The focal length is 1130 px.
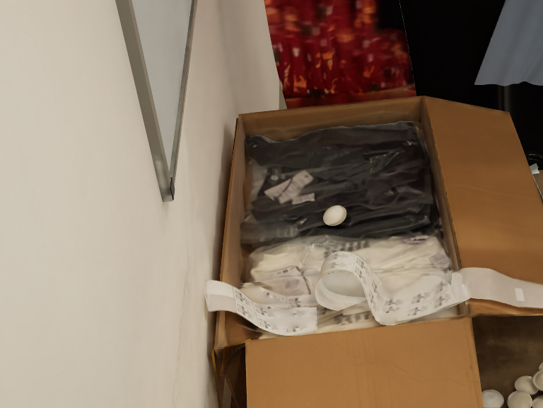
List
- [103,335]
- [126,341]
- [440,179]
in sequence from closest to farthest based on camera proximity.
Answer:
[103,335] → [126,341] → [440,179]

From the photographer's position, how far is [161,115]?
1524 millimetres

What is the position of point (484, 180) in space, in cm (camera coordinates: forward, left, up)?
(205.9, -38.8, 4.3)

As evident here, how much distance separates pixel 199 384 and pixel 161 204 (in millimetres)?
350

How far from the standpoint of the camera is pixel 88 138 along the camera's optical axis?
115.1 cm

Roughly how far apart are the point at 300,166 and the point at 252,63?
0.813m

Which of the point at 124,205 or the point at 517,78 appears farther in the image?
the point at 517,78

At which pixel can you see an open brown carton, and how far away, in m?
(493, 185), 2.053 m

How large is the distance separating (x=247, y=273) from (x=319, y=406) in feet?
1.340

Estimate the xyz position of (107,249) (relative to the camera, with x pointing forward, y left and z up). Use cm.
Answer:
(119.9, 17.4, -4.8)

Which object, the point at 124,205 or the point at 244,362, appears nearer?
the point at 124,205

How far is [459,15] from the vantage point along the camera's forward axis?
2191mm

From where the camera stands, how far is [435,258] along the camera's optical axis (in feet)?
6.436

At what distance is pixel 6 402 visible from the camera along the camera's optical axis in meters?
0.846

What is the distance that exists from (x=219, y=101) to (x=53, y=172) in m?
1.223

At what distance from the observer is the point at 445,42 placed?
2.256 m

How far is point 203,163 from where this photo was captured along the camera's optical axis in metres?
1.952

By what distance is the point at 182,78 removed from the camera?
171.8cm
